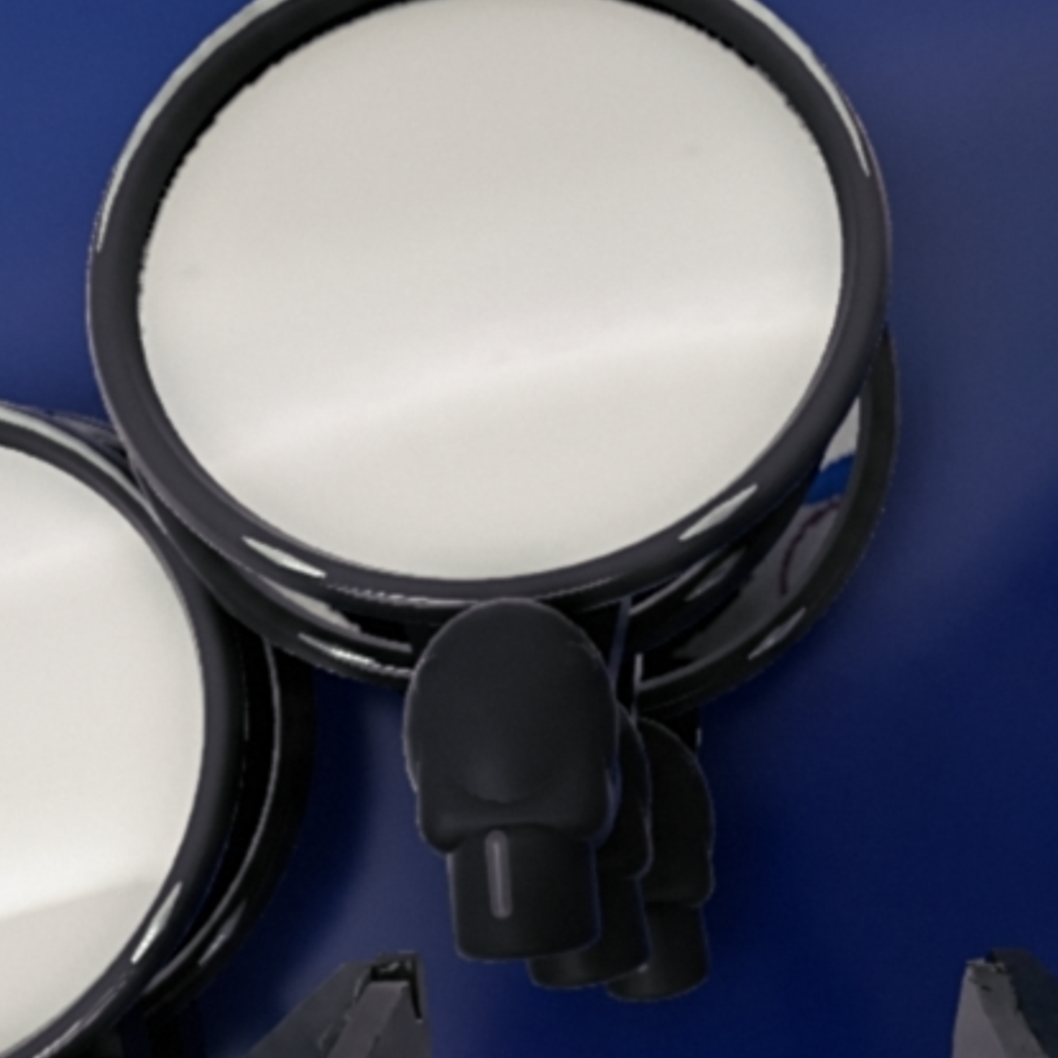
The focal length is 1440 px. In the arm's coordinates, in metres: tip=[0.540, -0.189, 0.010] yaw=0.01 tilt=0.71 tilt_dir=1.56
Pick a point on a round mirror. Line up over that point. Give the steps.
Round mirror: at (402, 177)
Where the gripper would land: (686, 969)
Error right in the image ≈ -0.028 m
Error up in the image ≈ 0.080 m
Image right, in the arm's axes = (cos(yaw), sin(yaw)) = (cos(0.01), sin(0.01)) = (1.000, 0.010)
Image up, in the arm's axes = (-sin(yaw), cos(yaw)) = (-0.010, 1.000)
Move = error right * image right + error up * image up = -0.028 * (1.000, 0.010) + 0.080 * (-0.010, 1.000) = (-0.029, 0.080) m
New position = tip + move = (0.540, -0.189) + (-0.029, 0.080) = (0.511, -0.109) m
Distance to move = sqrt((-0.029)^2 + 0.080^2) = 0.085 m
Already lined up (within 0.02 m)? 0.085 >= 0.02, so no
